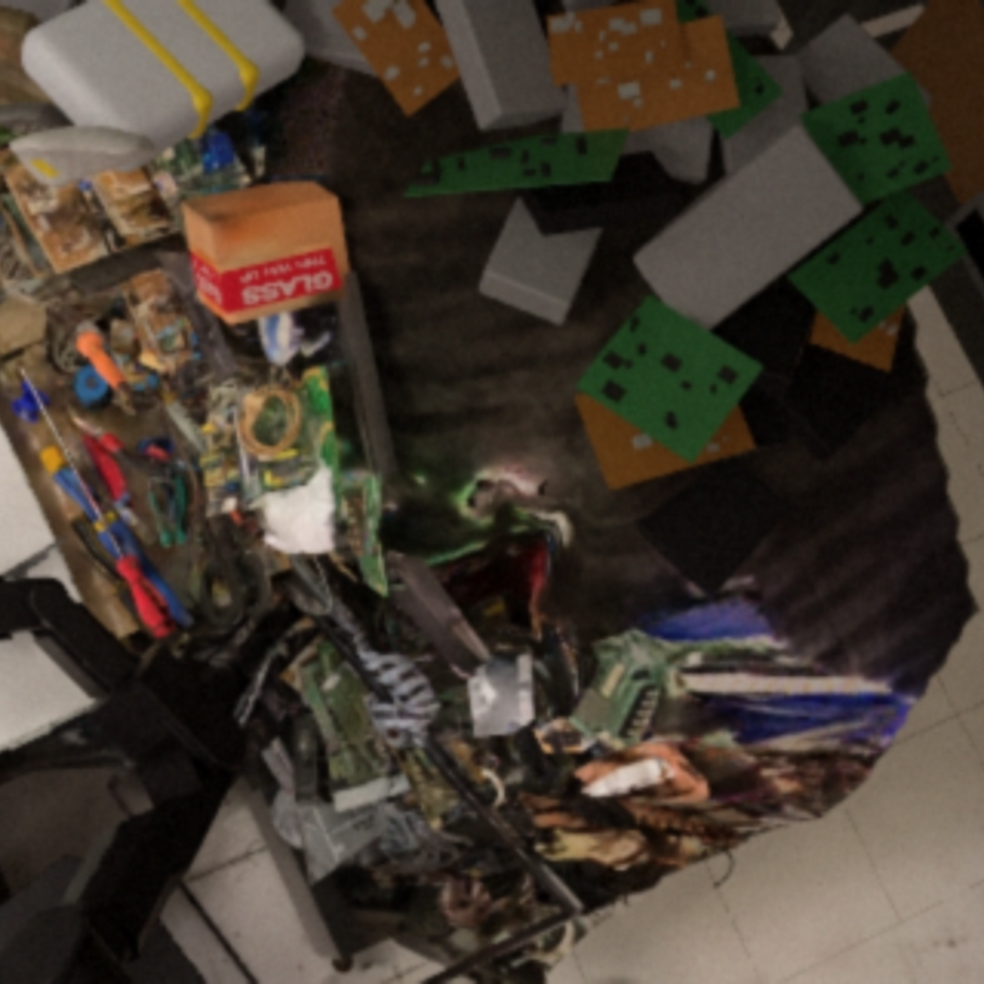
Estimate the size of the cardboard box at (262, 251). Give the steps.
Physical span ≈ 18.9 cm
Endpoints: (194, 264), (343, 236)
Span in the image = √((343 − 194)² + (264 − 236)²) = 152 px
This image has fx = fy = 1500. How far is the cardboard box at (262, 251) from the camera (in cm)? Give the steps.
Depth = focal length × physical span / span in the image = 1500 × 18.9 / 152 = 186.5 cm
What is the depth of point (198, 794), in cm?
173.1
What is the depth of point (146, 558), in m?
1.990
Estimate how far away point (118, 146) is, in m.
1.686
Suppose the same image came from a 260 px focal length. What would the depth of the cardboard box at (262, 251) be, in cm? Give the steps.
Depth = focal length × physical span / span in the image = 260 × 18.9 / 152 = 32.3 cm
